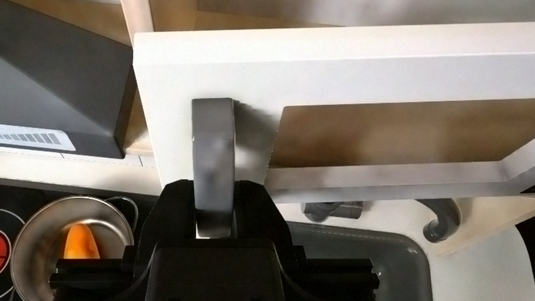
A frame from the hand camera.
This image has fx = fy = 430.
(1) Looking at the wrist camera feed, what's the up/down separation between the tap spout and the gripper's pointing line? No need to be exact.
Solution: 16cm down
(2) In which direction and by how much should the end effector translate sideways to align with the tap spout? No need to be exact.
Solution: 21cm to the right
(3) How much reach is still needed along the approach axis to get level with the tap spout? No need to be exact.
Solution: 17cm
